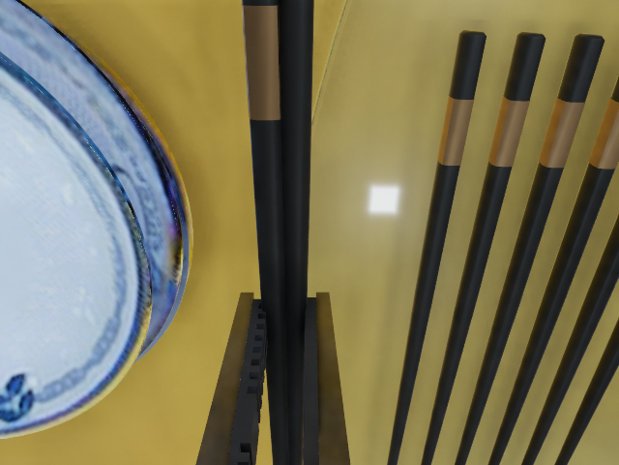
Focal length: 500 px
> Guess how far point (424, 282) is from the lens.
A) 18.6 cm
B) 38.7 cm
A
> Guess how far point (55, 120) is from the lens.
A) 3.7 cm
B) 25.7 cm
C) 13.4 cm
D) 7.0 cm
C
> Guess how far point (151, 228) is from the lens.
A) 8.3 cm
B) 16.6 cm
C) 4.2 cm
B
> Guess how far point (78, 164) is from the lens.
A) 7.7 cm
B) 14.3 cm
B
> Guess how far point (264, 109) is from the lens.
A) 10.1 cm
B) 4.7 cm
A
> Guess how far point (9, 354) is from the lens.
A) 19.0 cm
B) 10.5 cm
A
